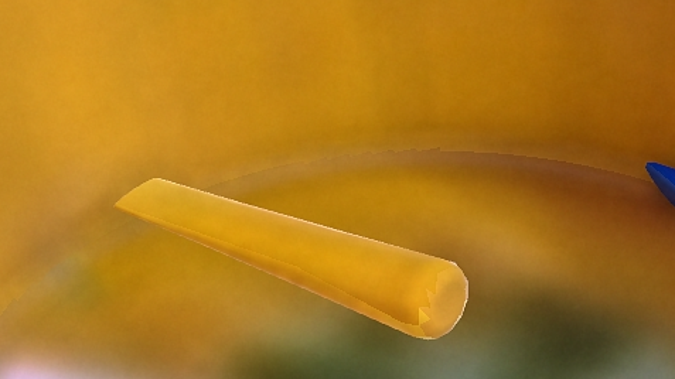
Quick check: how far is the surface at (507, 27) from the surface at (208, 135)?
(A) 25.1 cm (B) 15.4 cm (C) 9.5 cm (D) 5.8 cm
C
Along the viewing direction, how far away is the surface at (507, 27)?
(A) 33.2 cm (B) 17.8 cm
A
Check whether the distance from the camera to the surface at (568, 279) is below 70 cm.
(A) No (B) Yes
B
